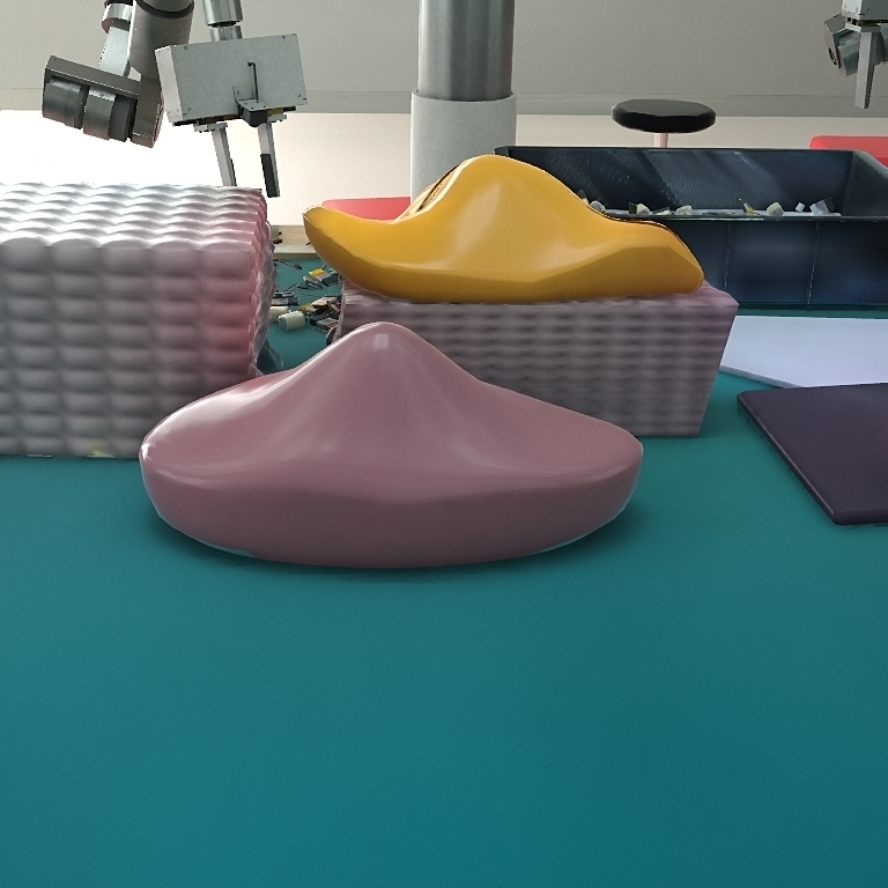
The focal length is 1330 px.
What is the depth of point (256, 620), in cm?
89.3
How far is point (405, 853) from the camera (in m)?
0.695
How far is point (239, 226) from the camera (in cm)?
109.6
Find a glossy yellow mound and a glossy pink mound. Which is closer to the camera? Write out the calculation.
Glossy yellow mound: pixel (467, 258), depth ≈ 110.7 cm
Glossy pink mound: pixel (237, 475), depth ≈ 92.7 cm
Depths: 92.7 < 110.7
Closer: glossy pink mound
